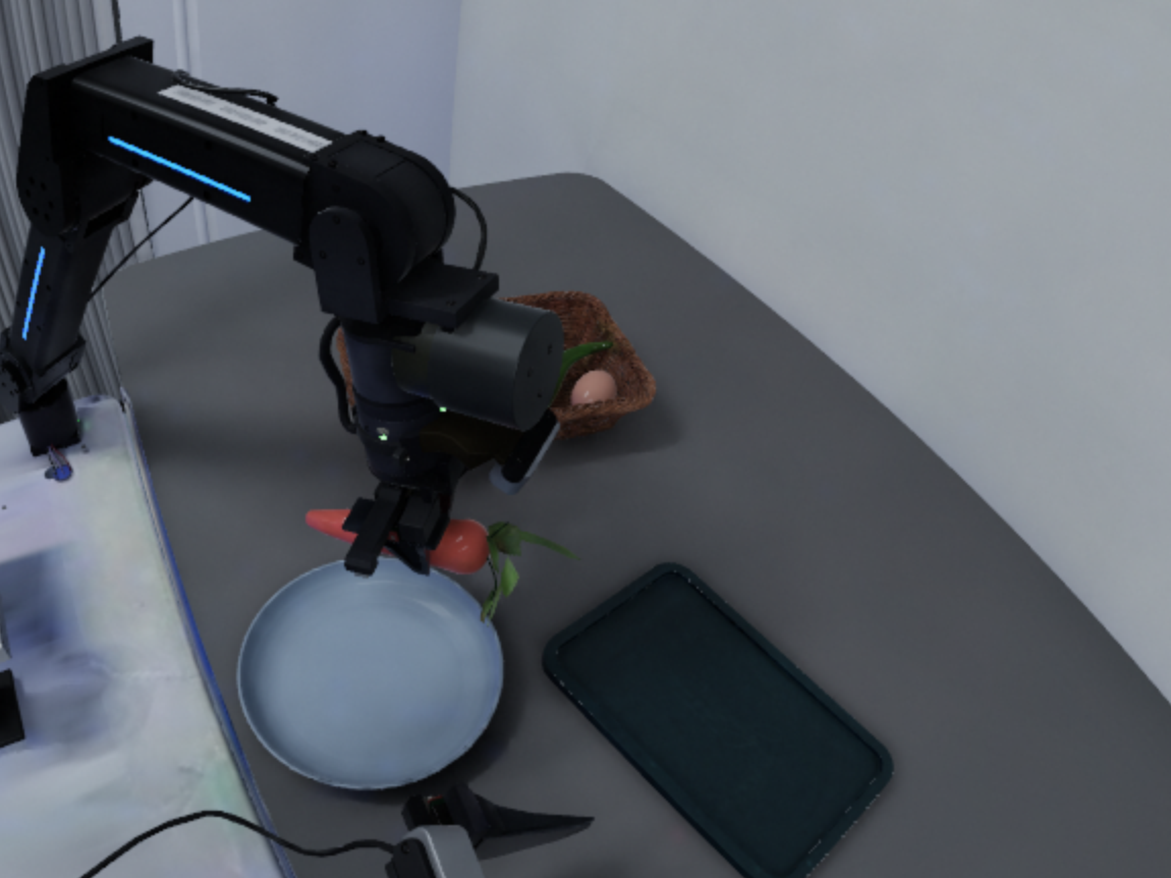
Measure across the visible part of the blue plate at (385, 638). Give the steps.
Physical size ~ 20.0 cm
Edge pixels: (238, 687), (503, 660)
Size in the image = sqrt((503 - 238)**2 + (687 - 660)**2) = 266 px
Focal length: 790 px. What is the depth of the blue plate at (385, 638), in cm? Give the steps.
Distance = focal length * physical size / size in the image = 790 * 20.0 / 266 = 59.4 cm
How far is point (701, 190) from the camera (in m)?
1.027
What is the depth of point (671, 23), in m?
0.946
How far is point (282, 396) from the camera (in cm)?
78.1
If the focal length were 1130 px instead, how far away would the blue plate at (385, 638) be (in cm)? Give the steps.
Distance = focal length * physical size / size in the image = 1130 * 20.0 / 266 = 85.0 cm
